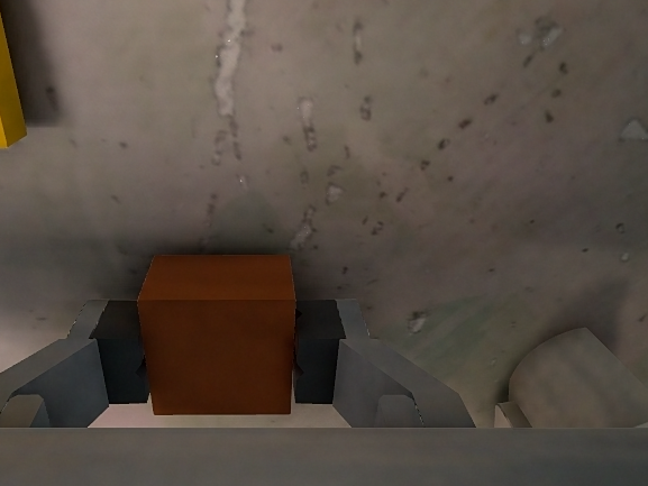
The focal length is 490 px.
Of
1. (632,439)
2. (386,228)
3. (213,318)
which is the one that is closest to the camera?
(632,439)

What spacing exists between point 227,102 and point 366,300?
0.06 meters

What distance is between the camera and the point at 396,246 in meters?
0.12

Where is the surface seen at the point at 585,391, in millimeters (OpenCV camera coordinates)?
(60, 36, 124)

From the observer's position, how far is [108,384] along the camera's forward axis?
0.10 metres

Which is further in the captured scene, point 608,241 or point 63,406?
point 608,241

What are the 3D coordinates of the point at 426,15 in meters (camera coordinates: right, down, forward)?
(0.018, -0.043, 0.100)

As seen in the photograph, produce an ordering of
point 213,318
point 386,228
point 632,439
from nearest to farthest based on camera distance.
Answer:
point 632,439, point 213,318, point 386,228

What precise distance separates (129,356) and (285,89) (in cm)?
6.3

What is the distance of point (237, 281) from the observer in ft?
0.33

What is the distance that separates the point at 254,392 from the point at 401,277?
0.05 meters

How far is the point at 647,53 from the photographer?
4.33 inches

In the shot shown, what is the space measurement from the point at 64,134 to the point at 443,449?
0.09 meters

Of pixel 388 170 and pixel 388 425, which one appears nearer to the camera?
pixel 388 425

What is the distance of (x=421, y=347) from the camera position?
0.14 meters

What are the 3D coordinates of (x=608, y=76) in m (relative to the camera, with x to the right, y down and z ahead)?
(0.056, -0.033, 0.111)

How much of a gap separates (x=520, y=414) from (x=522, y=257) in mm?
45

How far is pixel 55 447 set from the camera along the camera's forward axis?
5.7 centimetres

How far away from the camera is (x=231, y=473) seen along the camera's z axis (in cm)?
5.6

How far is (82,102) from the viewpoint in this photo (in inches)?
3.82

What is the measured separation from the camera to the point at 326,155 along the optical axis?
110 millimetres

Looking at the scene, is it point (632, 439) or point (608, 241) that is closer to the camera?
point (632, 439)

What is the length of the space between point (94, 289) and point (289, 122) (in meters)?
0.06
